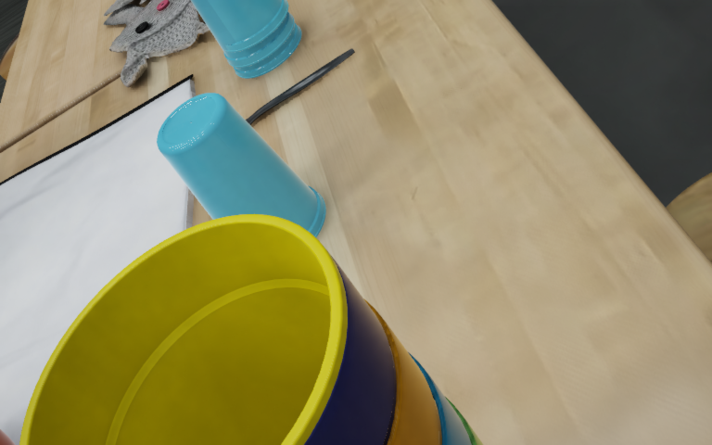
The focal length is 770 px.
[INFO] the black fork at (303, 83) distance to camera: 67.8 cm
[INFO] the gray crocheted animal at (168, 22) distance from viewpoint: 89.7 cm
[INFO] closer to viewer the blue cup at (212, 131) vs the spot at (48, 93): The blue cup at (212, 131)
[INFO] the spot at (566, 82) distance from viewpoint: 202.4 cm
[INFO] the spot at (685, 56) depth value: 188.3 cm
